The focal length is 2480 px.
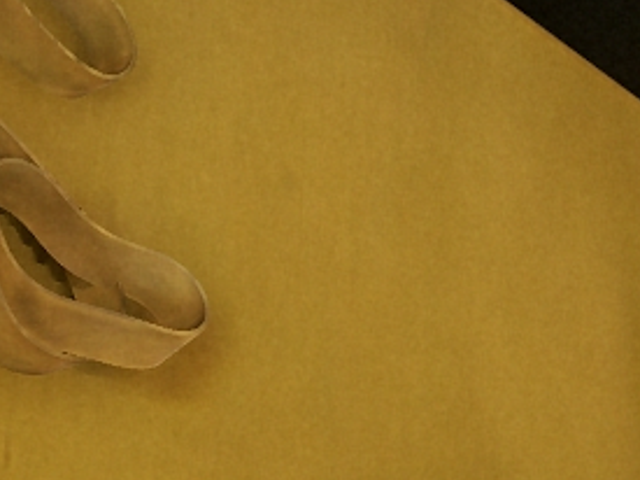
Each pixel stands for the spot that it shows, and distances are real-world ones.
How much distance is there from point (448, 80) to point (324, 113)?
5.6cm

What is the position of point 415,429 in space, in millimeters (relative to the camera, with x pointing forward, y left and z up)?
(534, -21, -41)

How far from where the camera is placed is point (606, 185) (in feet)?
2.101

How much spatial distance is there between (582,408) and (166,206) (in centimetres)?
14.5

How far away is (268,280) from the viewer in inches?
20.11

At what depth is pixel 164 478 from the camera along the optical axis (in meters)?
0.464

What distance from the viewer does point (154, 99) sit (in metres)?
0.502

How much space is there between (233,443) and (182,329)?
0.145 ft

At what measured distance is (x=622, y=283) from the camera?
2.065 ft

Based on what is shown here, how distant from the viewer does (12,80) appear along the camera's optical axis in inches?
18.48

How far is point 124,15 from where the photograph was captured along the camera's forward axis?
1.579 ft

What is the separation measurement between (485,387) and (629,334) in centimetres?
7.5

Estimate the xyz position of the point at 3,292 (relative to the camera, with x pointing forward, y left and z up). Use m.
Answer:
(0.426, 0.054, -0.009)

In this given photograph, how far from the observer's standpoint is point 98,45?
48.6cm

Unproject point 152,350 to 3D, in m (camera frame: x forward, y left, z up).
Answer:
(0.437, 0.029, -0.019)

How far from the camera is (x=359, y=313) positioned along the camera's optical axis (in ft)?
1.747
